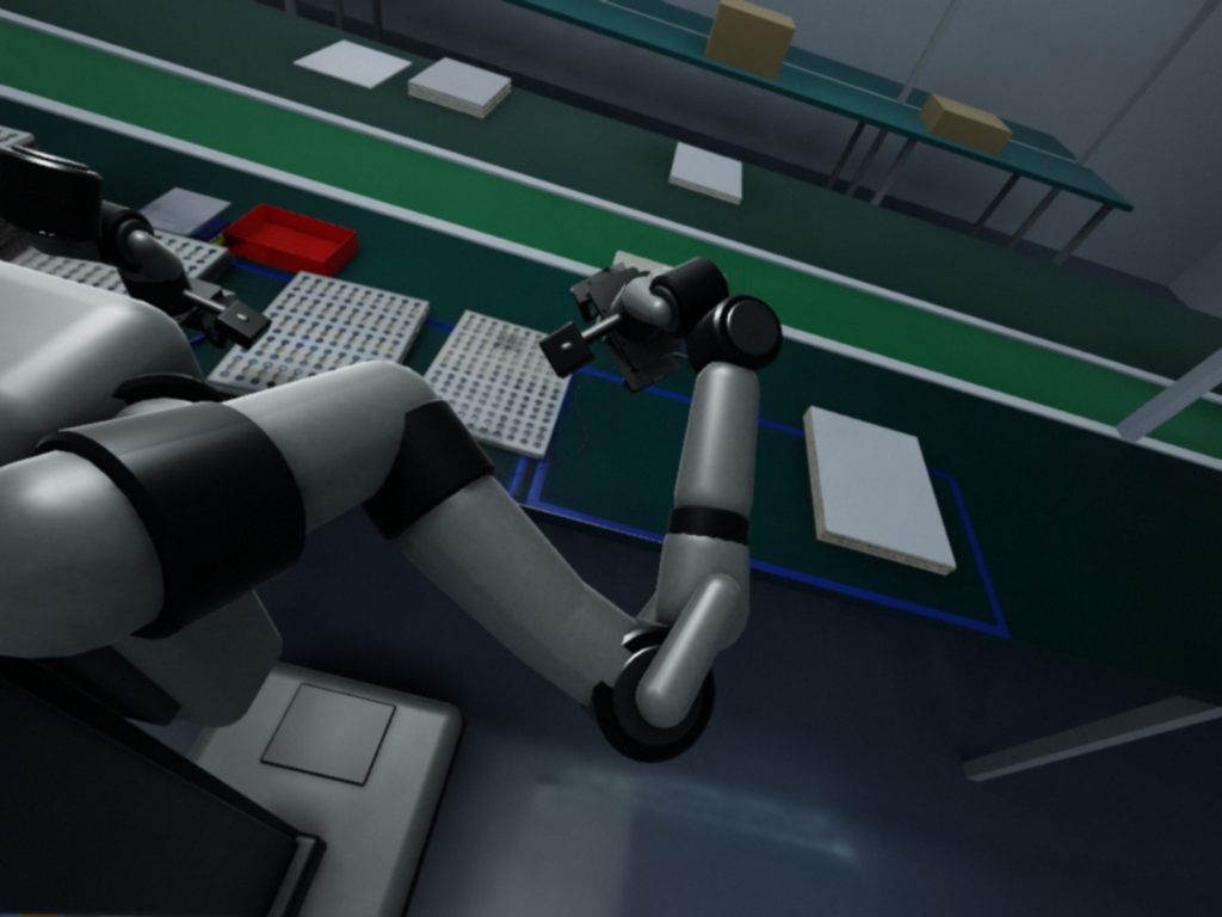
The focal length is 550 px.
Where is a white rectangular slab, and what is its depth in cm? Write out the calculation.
Location: (518, 354)
Edge pixels: (433, 361), (561, 404)
Apparent size = sqrt((561 - 433)^2 + (404 - 361)^2) = 135 px
Physical size ≈ 23.9 cm
Depth = focal length * physical size / apparent size = 550 * 23.9 / 135 = 97.4 cm
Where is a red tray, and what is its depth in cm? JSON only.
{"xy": [326, 253], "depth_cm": 110.0}
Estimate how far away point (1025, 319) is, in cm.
170.3
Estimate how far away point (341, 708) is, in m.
1.110
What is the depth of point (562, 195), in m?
1.506
